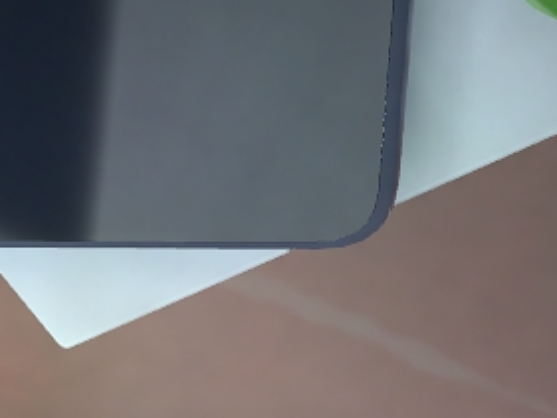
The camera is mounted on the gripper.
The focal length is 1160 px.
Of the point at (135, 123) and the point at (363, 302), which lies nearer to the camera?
The point at (135, 123)

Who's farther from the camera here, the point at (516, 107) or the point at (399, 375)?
The point at (399, 375)

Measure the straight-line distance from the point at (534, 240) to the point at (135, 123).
16.7 inches

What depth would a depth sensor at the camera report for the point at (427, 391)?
23.9 inches

